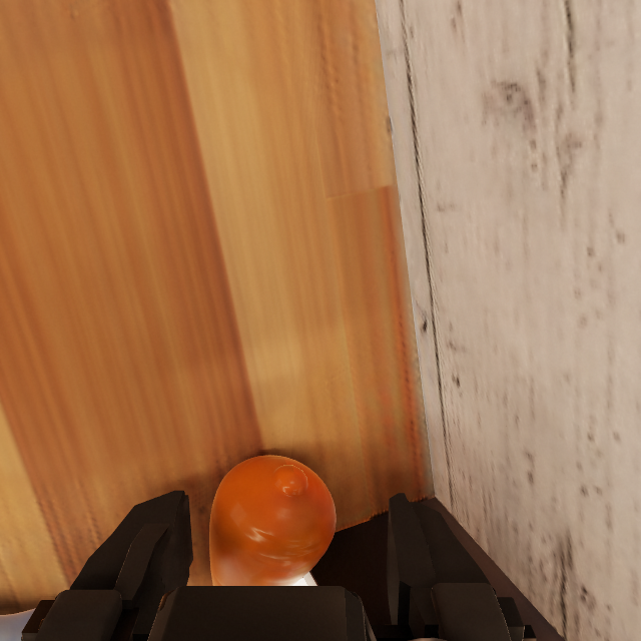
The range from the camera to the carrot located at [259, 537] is 0.143 m.
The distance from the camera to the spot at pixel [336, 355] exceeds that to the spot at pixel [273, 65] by 0.027 m.
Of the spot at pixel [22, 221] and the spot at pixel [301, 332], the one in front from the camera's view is the spot at pixel [22, 221].
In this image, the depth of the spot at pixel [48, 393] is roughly 0.148 m.
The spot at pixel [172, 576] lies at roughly 0.136 m from the camera.
